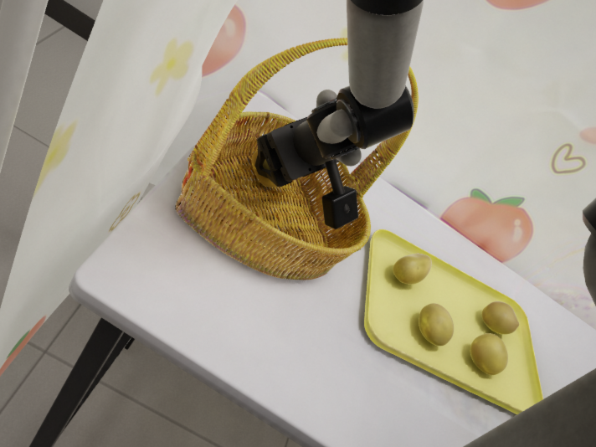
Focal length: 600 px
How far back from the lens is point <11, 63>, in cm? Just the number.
39.2
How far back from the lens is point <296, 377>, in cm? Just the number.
68.2
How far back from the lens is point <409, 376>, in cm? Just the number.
77.2
